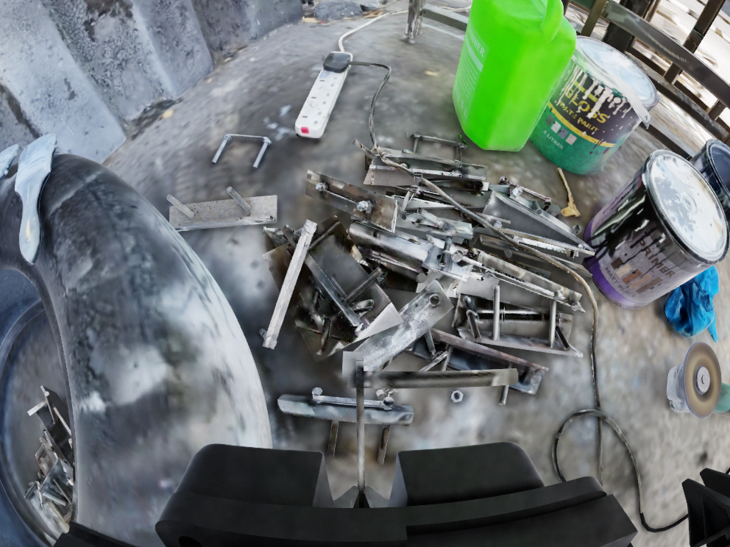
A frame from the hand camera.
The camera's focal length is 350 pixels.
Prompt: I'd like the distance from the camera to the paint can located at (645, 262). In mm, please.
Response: approx. 350 mm

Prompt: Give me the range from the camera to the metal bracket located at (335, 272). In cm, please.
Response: approx. 40.4 cm

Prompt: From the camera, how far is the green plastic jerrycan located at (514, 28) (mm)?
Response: approx. 331 mm

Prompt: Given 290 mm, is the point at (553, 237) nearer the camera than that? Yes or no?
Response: no

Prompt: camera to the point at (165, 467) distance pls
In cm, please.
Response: approx. 17.4 cm

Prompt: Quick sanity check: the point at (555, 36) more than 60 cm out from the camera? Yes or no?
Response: no

